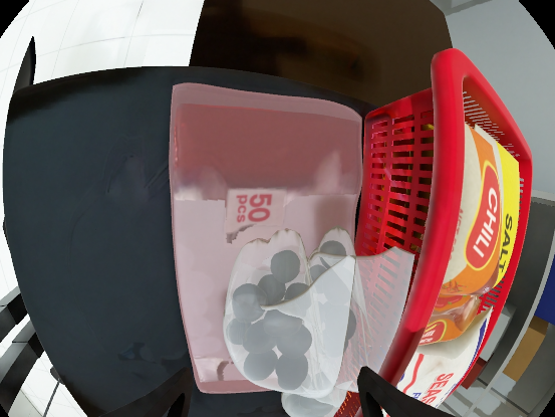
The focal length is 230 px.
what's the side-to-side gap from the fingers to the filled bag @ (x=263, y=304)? left: 0.007 m
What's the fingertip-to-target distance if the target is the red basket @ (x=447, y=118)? roughly 0.160 m
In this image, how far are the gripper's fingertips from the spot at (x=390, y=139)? roughly 0.175 m
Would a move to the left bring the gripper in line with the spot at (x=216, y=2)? yes
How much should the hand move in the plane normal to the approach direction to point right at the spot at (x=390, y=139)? right: 0.086 m, then up: 0.132 m
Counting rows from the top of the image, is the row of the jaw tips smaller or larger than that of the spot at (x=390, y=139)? larger
